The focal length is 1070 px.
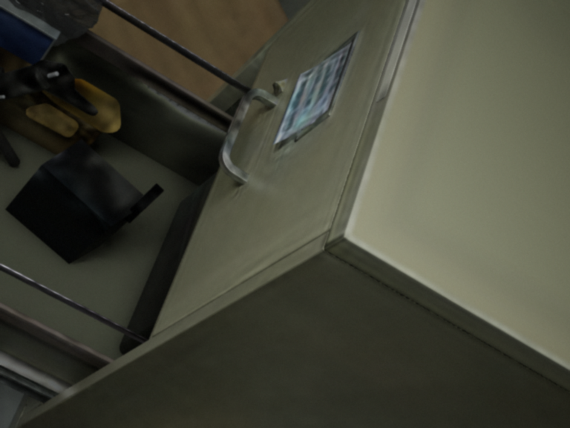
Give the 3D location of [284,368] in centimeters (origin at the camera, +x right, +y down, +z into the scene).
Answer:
(0.0, 12.5, 86.8)

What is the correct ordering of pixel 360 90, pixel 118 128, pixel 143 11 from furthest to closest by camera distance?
1. pixel 143 11
2. pixel 118 128
3. pixel 360 90

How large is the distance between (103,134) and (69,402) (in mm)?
366

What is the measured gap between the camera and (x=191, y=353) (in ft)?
2.954

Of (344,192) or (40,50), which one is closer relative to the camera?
(344,192)

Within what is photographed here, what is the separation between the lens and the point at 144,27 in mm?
1124

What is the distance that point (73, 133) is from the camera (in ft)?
3.984

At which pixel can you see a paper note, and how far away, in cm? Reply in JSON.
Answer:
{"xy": [309, 85], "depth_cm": 88.9}

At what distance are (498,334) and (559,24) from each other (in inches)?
10.54

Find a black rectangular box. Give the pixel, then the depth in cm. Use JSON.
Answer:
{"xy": [74, 191], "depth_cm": 113.3}

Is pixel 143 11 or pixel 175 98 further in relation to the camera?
pixel 143 11

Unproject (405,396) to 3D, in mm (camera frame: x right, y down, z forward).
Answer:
(94, 143, 841)

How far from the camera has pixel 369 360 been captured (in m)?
0.806

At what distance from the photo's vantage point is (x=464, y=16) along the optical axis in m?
0.784

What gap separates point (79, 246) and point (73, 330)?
3.93 inches

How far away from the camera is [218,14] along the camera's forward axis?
5.428ft

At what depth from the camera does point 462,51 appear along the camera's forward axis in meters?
0.771

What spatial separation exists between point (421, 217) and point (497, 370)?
135mm

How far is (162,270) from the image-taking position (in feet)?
4.096
